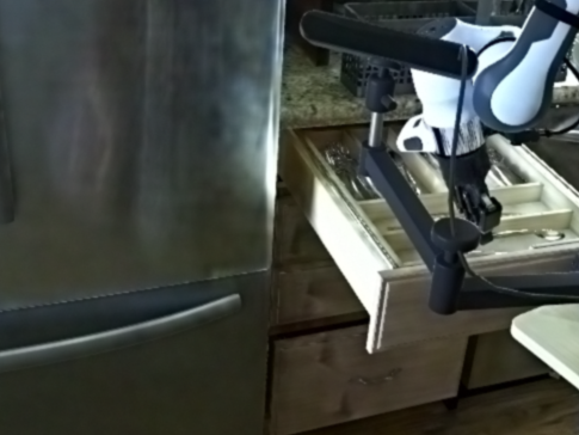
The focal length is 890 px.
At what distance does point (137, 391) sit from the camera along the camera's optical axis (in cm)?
158.2

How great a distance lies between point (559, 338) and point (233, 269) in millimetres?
573

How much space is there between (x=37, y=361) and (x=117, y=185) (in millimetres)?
296

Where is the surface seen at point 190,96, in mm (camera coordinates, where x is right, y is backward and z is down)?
(-141, -1331, -176)

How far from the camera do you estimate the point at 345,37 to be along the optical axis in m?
0.847

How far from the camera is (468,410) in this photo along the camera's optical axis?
224.1 centimetres

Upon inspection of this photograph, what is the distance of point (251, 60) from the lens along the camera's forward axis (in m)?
1.335

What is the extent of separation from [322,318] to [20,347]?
2.147 feet

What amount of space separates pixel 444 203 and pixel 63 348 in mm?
650

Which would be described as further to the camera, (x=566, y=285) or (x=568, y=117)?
(x=568, y=117)

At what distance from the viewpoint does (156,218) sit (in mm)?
1418

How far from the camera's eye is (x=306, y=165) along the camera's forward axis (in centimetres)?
153.5

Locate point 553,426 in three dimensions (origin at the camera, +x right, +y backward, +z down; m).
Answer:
(0.672, -2.201, 0.534)

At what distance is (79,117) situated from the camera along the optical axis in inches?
50.95

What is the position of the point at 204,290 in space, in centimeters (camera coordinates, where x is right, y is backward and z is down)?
(-13.9, -152.1, 12.3)

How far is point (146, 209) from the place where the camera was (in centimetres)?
140.4

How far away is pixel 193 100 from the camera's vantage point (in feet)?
4.387

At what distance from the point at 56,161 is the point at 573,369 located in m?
0.774

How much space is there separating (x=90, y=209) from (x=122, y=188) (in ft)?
0.185
